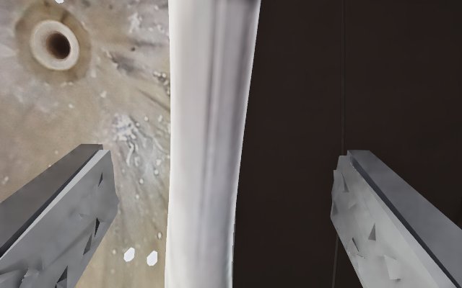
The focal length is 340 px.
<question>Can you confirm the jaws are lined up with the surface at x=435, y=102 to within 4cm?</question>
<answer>No.</answer>
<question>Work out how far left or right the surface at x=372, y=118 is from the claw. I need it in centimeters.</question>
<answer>4.5cm to the right, roughly.</answer>
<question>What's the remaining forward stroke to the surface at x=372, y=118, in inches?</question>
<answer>The surface at x=372, y=118 is 1.5in ahead.</answer>
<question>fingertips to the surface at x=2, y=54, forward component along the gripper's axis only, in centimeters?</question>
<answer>23.3cm in the pointing direction.</answer>
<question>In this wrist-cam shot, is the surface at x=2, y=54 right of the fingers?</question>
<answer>No.</answer>
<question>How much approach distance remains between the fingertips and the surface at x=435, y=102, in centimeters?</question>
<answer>3.6cm forward.</answer>
